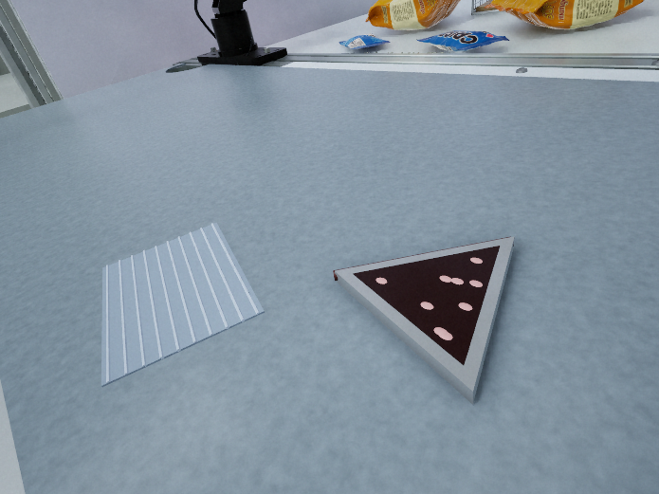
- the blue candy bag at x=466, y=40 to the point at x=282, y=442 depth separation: 38 cm.
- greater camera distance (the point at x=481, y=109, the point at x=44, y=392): The point at x=481, y=109.
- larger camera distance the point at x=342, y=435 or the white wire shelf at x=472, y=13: The white wire shelf at x=472, y=13.
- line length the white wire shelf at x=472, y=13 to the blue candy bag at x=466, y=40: 33 cm.
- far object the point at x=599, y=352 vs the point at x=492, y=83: The point at x=492, y=83.
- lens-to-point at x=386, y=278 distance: 15 cm.
